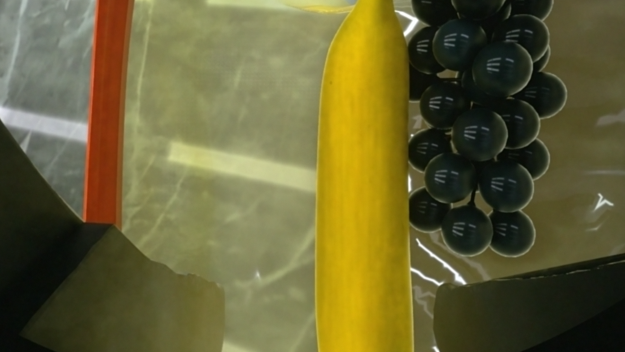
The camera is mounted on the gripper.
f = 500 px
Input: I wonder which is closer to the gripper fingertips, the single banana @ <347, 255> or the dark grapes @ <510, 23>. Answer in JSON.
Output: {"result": "single banana"}
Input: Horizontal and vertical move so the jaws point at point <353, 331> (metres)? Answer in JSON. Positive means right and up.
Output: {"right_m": 0.013, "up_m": -0.053}
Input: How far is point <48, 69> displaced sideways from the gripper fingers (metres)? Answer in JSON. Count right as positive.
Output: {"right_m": -0.164}
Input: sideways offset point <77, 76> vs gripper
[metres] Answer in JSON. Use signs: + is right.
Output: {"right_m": -0.141}
